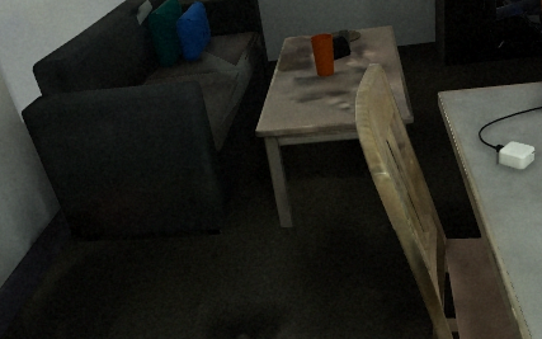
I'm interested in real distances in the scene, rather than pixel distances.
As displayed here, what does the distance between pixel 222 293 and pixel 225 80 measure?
40.24 inches

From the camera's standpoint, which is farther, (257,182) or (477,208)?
(257,182)

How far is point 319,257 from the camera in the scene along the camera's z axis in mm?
1962

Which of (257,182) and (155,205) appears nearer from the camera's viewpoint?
(155,205)

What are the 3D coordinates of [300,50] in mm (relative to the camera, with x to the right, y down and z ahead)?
(142, -580, 2606)

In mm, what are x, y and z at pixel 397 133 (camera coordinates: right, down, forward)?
(260, -73, 1099)

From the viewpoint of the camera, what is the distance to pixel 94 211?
7.054 feet

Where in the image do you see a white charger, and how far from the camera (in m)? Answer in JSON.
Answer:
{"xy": [523, 152], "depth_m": 0.898}

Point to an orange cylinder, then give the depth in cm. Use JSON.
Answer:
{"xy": [320, 62], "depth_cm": 222.5}

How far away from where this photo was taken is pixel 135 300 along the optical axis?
1926mm

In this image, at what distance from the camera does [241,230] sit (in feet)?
7.154

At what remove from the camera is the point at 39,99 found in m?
2.026

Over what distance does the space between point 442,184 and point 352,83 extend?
0.566 meters

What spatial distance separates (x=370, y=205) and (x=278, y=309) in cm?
64.1

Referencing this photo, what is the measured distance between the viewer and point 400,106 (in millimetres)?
1902

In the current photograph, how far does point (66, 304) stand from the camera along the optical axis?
1.969m

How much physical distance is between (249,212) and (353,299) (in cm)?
67.9

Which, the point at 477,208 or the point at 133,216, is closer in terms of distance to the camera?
the point at 477,208

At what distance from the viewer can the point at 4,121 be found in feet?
6.520
